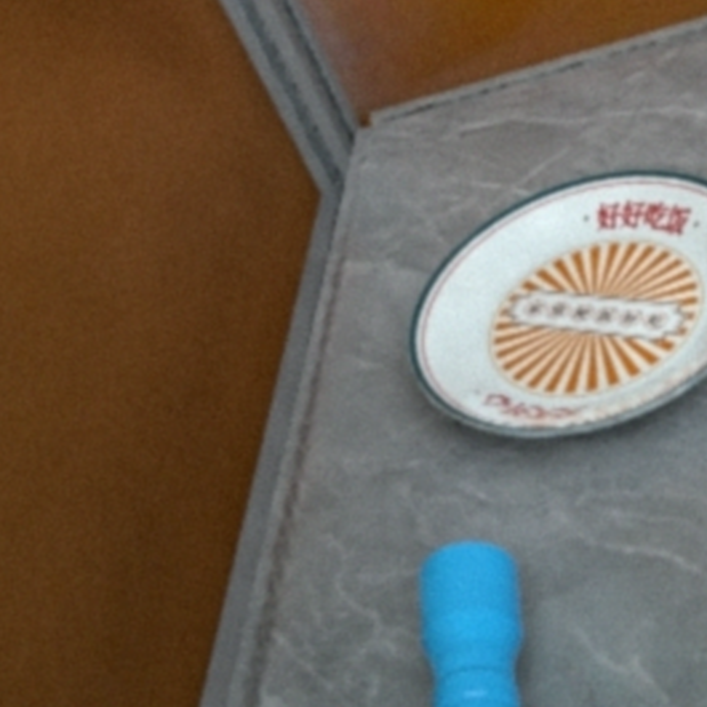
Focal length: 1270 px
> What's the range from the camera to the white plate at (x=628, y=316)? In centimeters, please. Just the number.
58.5
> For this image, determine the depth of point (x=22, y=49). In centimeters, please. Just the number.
56.5
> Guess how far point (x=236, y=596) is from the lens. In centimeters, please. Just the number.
62.4
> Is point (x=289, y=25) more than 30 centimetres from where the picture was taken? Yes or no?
yes
